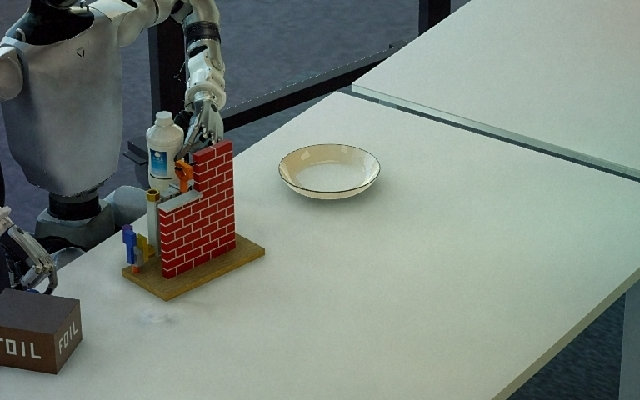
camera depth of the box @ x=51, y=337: 3.57 metres
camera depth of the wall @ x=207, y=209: 3.83 metres
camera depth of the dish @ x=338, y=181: 4.13 metres
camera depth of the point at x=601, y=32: 4.71 metres
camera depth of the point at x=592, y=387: 4.90 metres
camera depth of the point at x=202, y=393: 3.55 metres
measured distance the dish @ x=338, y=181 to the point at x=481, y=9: 0.83 metres
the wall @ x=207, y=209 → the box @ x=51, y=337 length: 0.40 metres
